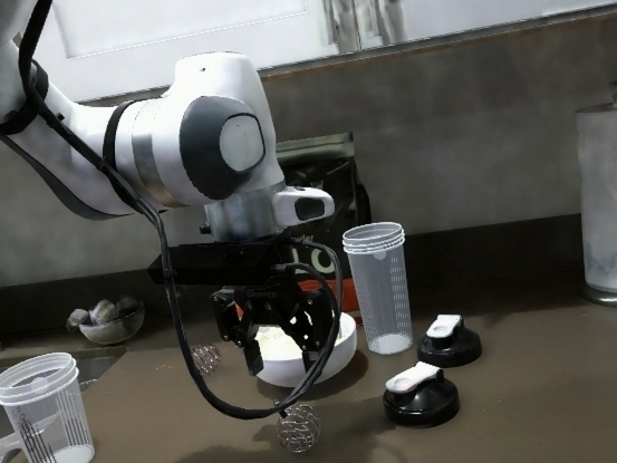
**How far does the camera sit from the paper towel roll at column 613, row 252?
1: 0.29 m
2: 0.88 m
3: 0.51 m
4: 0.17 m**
2

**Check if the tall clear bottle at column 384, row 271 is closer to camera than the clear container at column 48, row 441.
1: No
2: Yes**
1

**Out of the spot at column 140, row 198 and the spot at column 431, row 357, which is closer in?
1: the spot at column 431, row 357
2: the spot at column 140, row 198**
2

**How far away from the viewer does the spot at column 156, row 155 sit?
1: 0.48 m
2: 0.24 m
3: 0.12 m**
1

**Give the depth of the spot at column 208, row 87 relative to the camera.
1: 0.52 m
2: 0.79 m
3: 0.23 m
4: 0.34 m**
1

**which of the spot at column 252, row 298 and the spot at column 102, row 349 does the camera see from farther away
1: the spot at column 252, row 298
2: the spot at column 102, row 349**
2

